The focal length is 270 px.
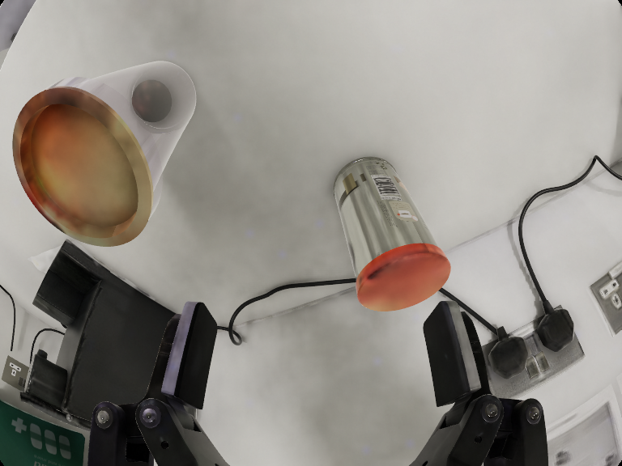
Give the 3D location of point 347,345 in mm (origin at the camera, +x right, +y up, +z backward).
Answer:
(54, -168, -372)

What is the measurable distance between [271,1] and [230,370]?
0.532m

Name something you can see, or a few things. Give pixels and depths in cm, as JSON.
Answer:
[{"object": "clear plastic tub", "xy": [172, 103], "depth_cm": 14.1}, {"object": "canister lid", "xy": [414, 280], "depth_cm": 18.6}, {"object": "silver canister", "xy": [361, 199], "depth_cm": 22.2}]

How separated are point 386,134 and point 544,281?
30.9 cm

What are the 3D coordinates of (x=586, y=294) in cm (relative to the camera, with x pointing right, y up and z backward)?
(38.6, -8.6, -22.0)

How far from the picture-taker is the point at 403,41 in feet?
0.582

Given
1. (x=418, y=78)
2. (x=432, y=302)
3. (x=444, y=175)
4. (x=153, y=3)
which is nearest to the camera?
(x=153, y=3)

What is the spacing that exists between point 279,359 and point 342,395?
0.127 m

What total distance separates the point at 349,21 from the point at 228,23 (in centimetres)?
9.7

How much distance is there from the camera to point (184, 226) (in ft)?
0.990

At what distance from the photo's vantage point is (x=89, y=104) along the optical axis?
0.074 metres

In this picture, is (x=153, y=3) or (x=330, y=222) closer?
(x=153, y=3)

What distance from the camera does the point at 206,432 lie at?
0.360 metres

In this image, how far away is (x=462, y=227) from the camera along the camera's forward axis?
35.1cm

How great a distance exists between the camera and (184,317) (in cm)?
8.2

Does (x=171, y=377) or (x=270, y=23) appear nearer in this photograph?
(x=171, y=377)

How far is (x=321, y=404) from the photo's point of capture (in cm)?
32.7

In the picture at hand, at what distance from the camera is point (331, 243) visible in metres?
0.348
